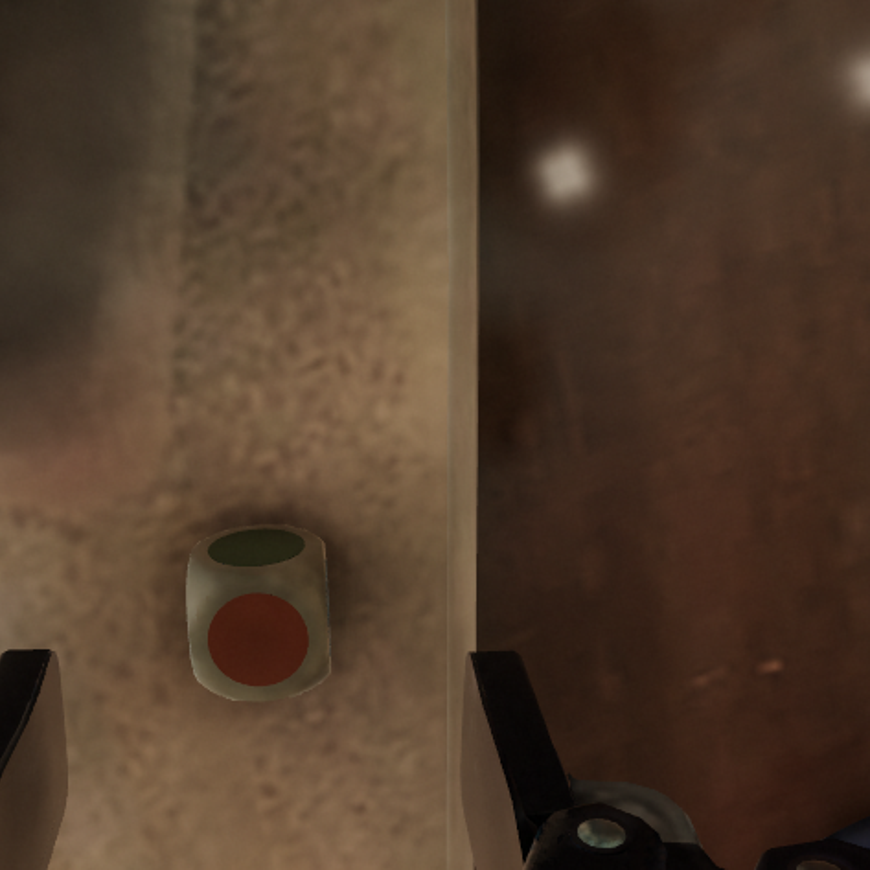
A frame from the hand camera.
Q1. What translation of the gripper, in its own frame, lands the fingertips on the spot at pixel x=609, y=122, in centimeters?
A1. It's 5.1 cm right, 7.0 cm up and 5.3 cm forward.

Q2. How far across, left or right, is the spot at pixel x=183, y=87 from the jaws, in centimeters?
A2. Around 1.3 cm left.

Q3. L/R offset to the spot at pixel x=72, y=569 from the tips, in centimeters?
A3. Approximately 3.3 cm left.

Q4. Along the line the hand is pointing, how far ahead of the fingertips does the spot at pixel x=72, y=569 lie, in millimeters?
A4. Approx. 45 mm.

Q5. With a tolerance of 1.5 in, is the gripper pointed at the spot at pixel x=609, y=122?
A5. No

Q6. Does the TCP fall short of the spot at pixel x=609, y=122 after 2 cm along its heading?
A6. Yes

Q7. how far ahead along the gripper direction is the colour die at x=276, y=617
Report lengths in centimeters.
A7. Roughly 2.3 cm.

